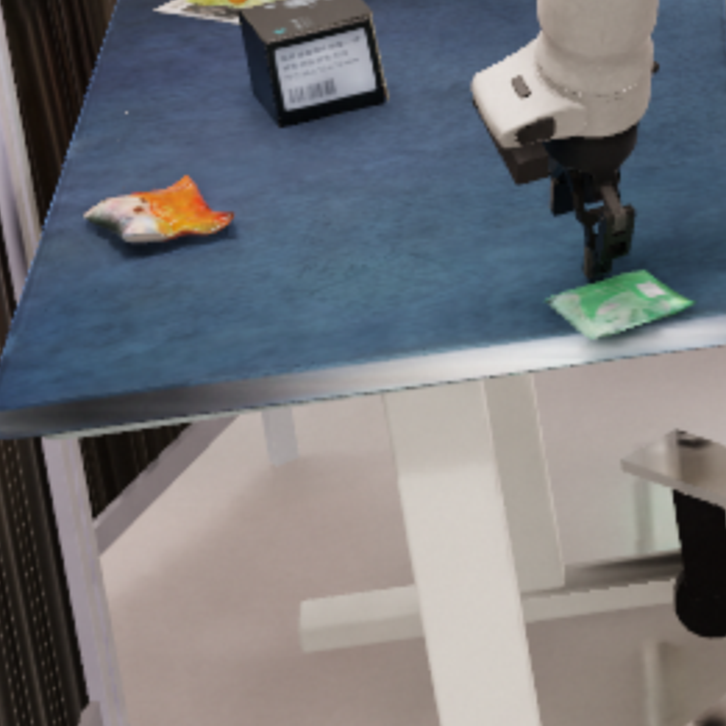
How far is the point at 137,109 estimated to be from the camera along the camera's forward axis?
3.87 m

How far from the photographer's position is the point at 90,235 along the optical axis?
3.59 m

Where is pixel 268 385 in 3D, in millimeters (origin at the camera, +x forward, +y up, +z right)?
(3254, -17, -72)

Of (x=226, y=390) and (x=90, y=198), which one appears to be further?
(x=90, y=198)

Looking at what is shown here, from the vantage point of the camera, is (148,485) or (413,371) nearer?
(413,371)

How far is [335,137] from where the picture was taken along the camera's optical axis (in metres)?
3.71

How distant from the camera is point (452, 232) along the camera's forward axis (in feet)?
11.35

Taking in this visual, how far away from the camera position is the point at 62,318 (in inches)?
134.92

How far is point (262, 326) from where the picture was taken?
10.960 feet

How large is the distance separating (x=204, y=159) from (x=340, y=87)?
0.14 metres

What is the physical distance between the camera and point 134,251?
3.54 metres

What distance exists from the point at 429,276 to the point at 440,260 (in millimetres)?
33

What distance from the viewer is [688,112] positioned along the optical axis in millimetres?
3626

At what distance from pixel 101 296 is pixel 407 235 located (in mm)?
253

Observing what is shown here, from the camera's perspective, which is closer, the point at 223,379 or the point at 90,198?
the point at 223,379

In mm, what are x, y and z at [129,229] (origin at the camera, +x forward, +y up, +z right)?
(3523, 110, -193)

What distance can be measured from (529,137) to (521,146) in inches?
0.46
